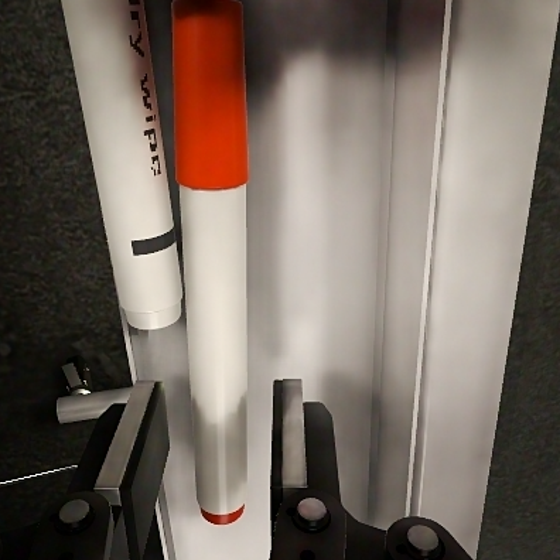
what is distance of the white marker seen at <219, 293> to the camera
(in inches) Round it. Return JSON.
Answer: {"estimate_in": 5}
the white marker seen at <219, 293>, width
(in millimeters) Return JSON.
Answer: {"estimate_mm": 15}
